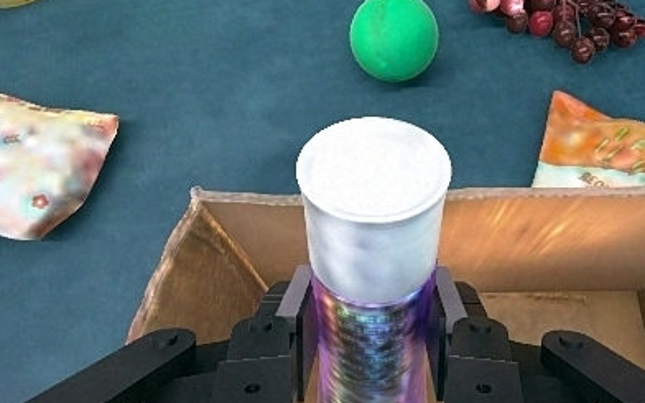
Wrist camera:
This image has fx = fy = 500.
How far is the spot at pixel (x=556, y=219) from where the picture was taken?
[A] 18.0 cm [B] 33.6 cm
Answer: A
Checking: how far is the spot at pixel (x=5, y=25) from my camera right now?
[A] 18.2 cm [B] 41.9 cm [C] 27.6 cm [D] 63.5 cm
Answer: B
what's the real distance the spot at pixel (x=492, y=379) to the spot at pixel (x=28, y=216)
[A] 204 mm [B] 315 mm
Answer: B
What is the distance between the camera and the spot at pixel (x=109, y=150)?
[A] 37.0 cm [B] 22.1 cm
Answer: A
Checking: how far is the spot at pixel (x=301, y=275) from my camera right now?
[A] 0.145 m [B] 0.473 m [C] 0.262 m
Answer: A
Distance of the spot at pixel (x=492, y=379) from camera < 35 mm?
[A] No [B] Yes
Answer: A
